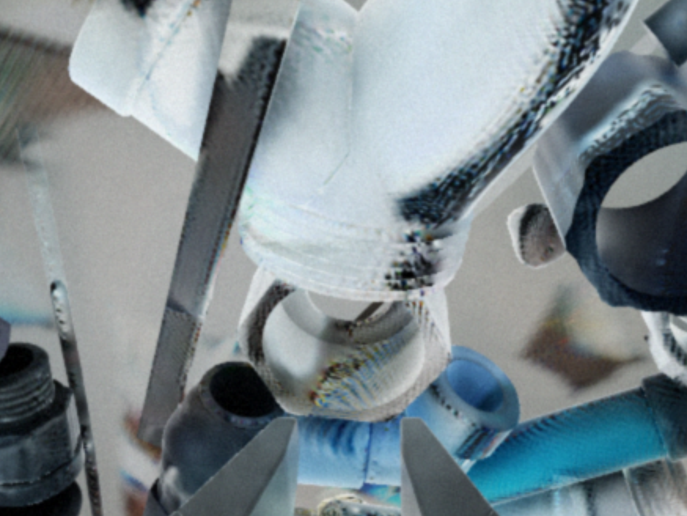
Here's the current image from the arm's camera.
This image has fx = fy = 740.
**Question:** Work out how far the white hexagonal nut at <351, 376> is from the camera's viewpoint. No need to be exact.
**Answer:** About 19 cm.

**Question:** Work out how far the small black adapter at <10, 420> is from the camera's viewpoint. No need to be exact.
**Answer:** About 20 cm.

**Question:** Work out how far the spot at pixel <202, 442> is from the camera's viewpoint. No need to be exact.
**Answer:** About 19 cm.

